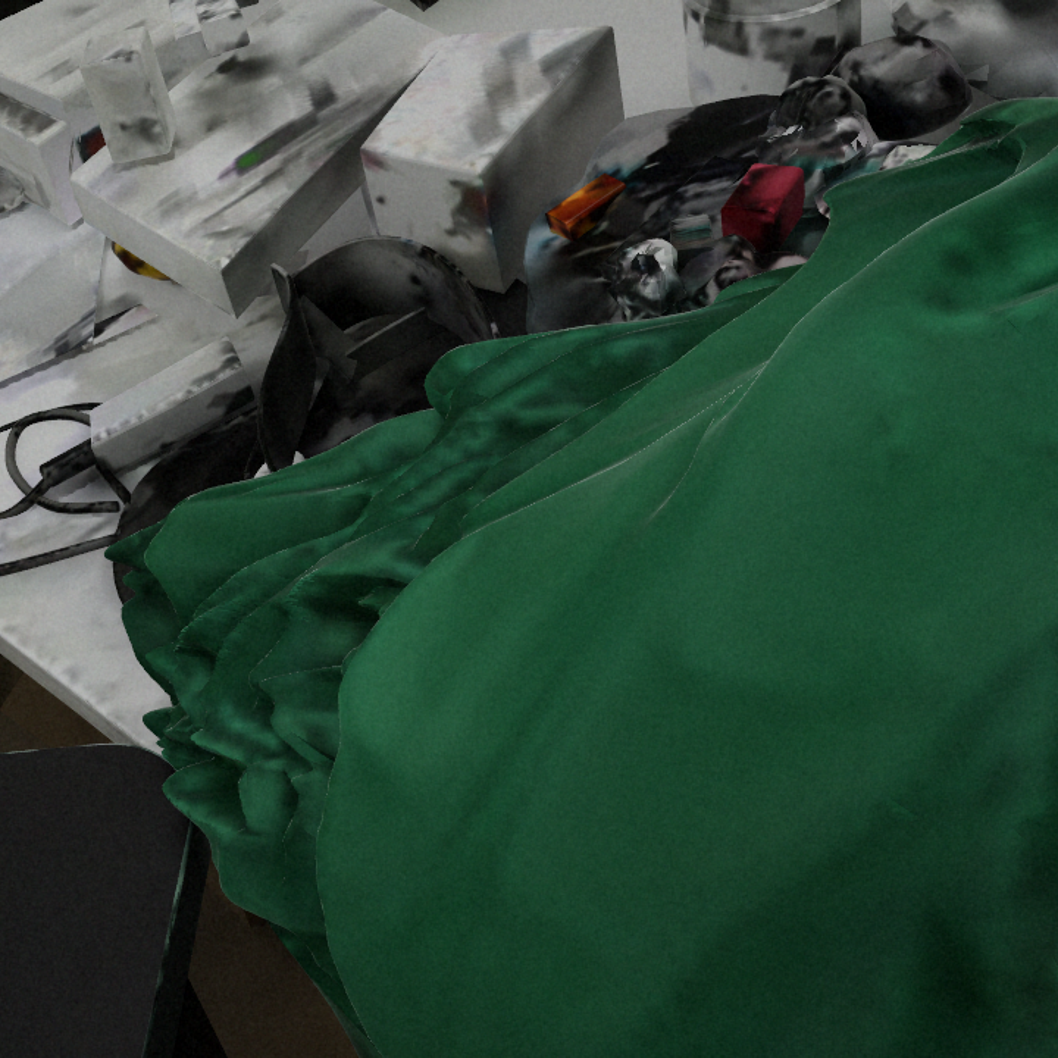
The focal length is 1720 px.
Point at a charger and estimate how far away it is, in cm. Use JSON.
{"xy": [200, 404], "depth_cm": 90.7}
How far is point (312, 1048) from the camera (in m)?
1.409
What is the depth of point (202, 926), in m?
1.524
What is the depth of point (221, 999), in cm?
146.2
